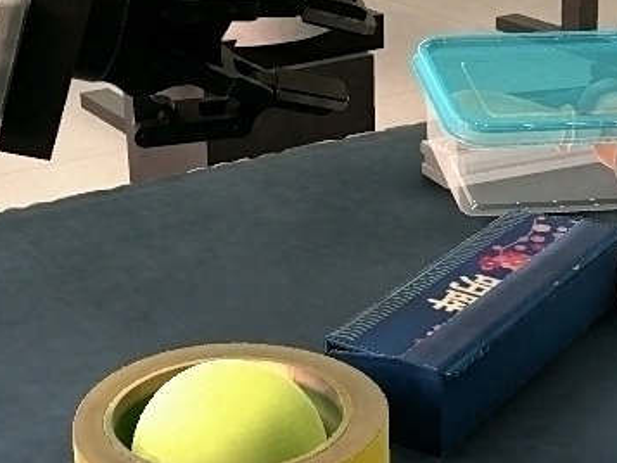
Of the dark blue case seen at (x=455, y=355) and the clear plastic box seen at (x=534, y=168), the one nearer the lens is the dark blue case.
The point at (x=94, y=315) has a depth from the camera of 0.68 m.
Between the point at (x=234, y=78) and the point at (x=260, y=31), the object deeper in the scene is the point at (x=260, y=31).
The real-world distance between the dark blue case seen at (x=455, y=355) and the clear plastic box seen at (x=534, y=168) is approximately 0.22 m.
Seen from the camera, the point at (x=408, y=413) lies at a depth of 0.55 m.
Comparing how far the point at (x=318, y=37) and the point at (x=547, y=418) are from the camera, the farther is the point at (x=318, y=37).
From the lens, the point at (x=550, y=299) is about 0.61 m away.
